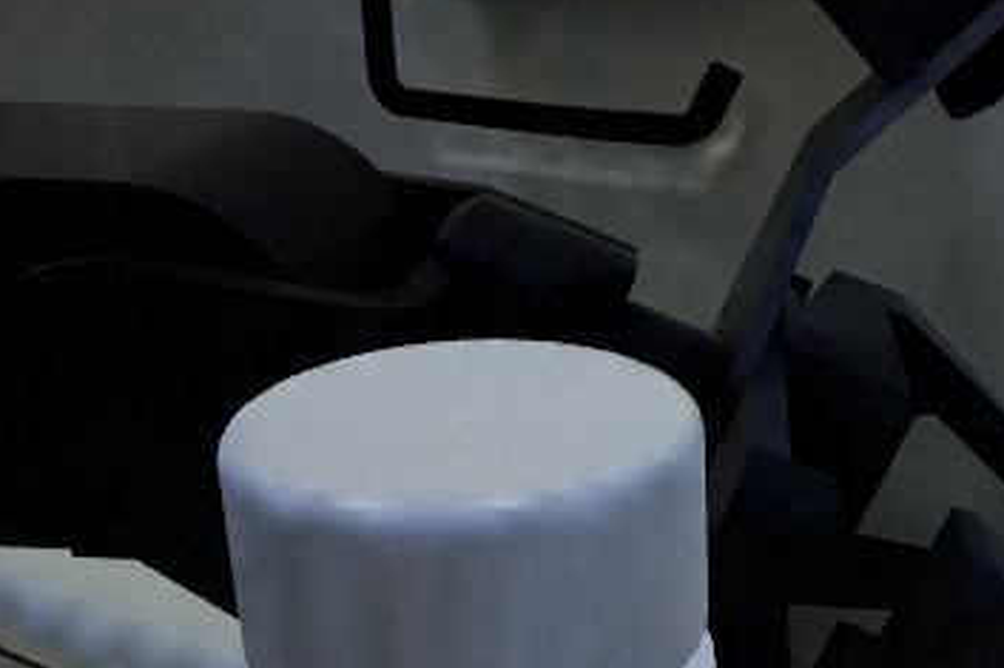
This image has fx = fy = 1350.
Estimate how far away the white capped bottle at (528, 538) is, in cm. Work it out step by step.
Physical size ≈ 2.8 cm
Endpoints: (231, 563), (705, 524)
Size in pixels = sqrt((705 - 231)^2 + (563 - 524)^2) = 476 px
Distance = focal length * physical size / size in pixels = 1350 * 2.8 / 476 = 7.9 cm
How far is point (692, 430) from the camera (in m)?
0.083
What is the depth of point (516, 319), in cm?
19.9
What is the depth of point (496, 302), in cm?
19.8
